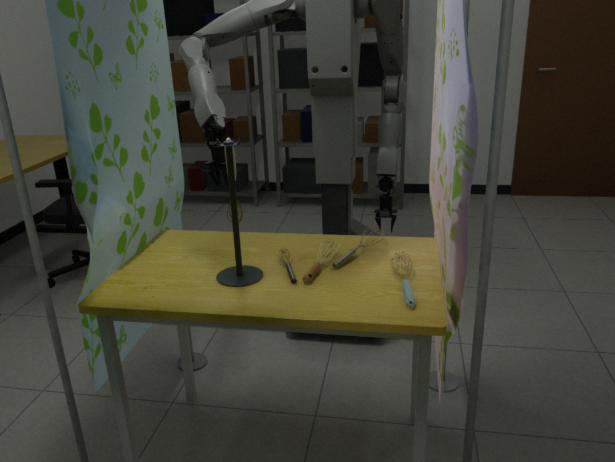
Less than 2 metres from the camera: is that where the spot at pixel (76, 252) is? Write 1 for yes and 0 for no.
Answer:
0
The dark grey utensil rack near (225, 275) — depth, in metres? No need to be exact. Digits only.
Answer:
1.7
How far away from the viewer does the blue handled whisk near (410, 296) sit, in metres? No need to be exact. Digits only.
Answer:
1.5
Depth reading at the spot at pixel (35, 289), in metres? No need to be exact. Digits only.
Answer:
3.3
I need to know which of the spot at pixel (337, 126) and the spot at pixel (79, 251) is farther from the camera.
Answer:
spot at pixel (79, 251)
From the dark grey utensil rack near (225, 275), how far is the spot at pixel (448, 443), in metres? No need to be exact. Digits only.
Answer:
1.1
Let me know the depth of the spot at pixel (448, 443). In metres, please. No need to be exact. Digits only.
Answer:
2.0
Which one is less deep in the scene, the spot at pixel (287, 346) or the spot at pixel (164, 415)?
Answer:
spot at pixel (164, 415)
